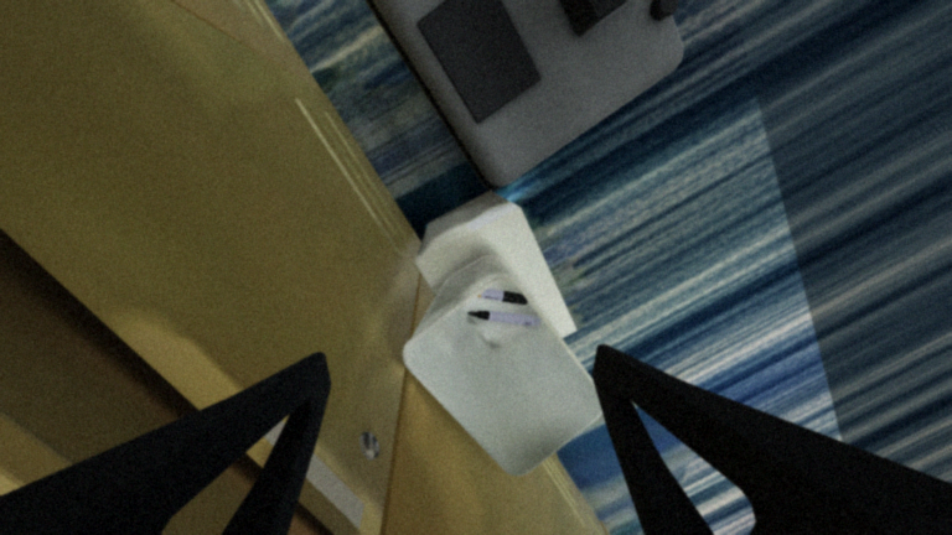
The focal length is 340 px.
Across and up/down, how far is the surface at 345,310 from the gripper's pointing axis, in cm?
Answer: The sideways and vertical offset from the gripper's axis to the surface at 345,310 is 10.9 cm to the left and 9.2 cm down.
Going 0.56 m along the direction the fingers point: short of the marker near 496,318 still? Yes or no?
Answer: no
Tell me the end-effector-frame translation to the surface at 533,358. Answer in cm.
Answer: The fingertips will meet the surface at 533,358 after a gripper-frame move of 10.8 cm to the right, 27.0 cm down and 32.4 cm forward.
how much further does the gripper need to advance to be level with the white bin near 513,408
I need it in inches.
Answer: Roughly 10.6 in ahead of the tips.
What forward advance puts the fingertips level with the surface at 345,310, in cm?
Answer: 18.7 cm.
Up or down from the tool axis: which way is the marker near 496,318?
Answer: In the gripper frame, pointing straight at the marker near 496,318 requires the gripper to move down.
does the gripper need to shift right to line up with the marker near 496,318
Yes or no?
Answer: yes
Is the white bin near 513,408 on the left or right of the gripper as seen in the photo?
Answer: Should be right.
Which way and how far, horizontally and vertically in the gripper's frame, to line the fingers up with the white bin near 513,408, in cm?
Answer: You'd move 7.1 cm to the right and 31.1 cm down.
